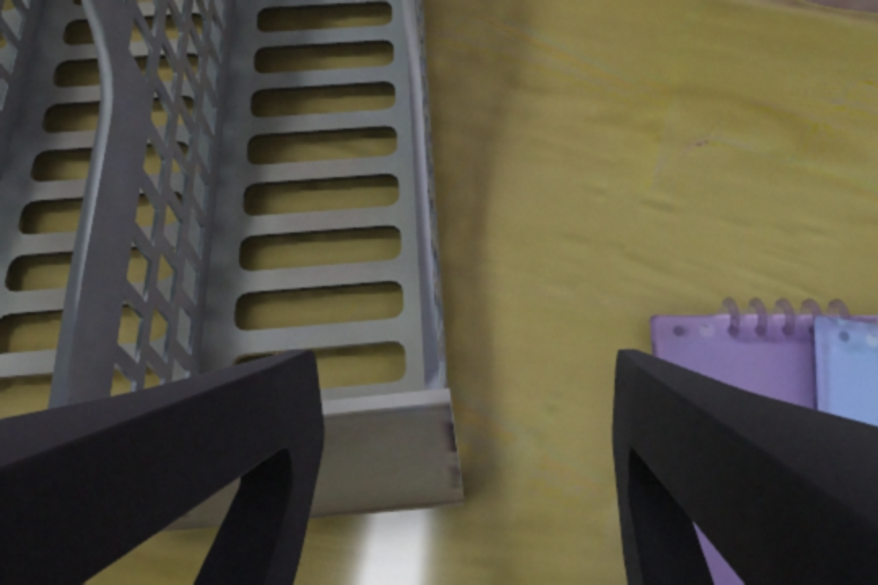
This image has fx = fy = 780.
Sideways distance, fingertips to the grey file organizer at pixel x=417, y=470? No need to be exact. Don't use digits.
Left: two centimetres.
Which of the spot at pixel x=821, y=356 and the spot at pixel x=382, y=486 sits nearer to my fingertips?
The spot at pixel x=382, y=486.
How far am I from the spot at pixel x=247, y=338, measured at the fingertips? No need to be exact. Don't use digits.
Eighteen centimetres.
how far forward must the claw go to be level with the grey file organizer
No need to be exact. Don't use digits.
Eight centimetres.
